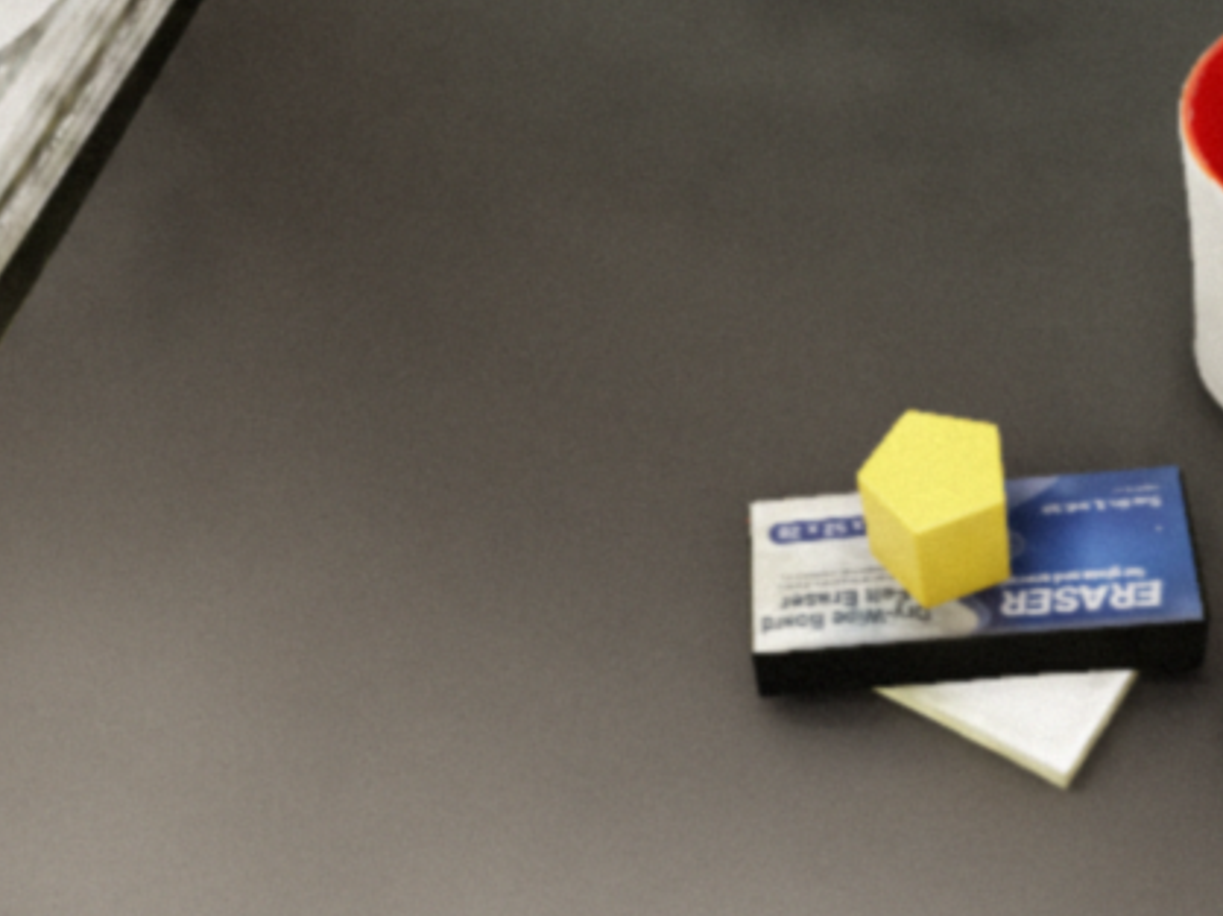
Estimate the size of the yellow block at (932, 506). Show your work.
True size ≈ 5.4 cm
Edge pixels: (923, 413), (942, 602)
Size in pixels = sqrt((942 - 923)^2 + (602 - 413)^2) = 190 px
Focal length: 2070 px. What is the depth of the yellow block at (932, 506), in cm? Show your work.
Depth = focal length * true size / size in pixels = 2070 * 5.4 / 190 = 58.8 cm
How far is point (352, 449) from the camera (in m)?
0.700
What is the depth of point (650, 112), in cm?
76.9
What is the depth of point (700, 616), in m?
0.639
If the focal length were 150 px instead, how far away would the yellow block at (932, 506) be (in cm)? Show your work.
Depth = focal length * true size / size in pixels = 150 * 5.4 / 190 = 4.3 cm
